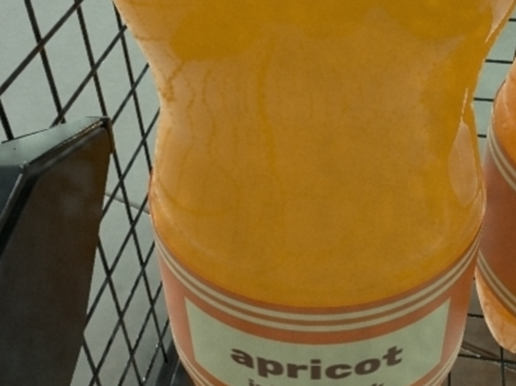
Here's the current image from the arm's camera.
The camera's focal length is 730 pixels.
### Exercise: find the lateral displacement from the fingertips to the black wire rack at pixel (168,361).
A: 3.9 centimetres right
B: 3.9 centimetres left
B

### Exercise: find the lateral displacement from the fingertips to pixel (53,64).
A: 10.8 centimetres right
B: 10.8 centimetres left
B

### Exercise: find the lateral displacement from the fingertips to pixel (507,198).
A: 3.3 centimetres left
B: 3.3 centimetres right
B

### Exercise: find the lateral displacement from the fingertips to pixel (176,127).
A: 2.8 centimetres left
B: 2.8 centimetres right
A

### fingertips to the black wire rack, forward component along the gripper's pointing direction only?
A: 2.9 centimetres
B: 5.8 centimetres
C: 11.8 centimetres
D: 1.4 centimetres
A

### Pixel (53,64): how far in front of the fingers, along the direction the hand points?
A: 18.5 centimetres
B: 37.0 centimetres
A

### What's the z-distance of pixel (176,127) from the camera?
A: 8.0 centimetres
B: 4.0 centimetres
C: 5.6 centimetres
D: 11.3 centimetres
D

### How far in front of the tool tip does pixel (507,198) sit along the gripper's pointing direction, ignoring sideways offset? (Unit: cm)
2.4 centimetres

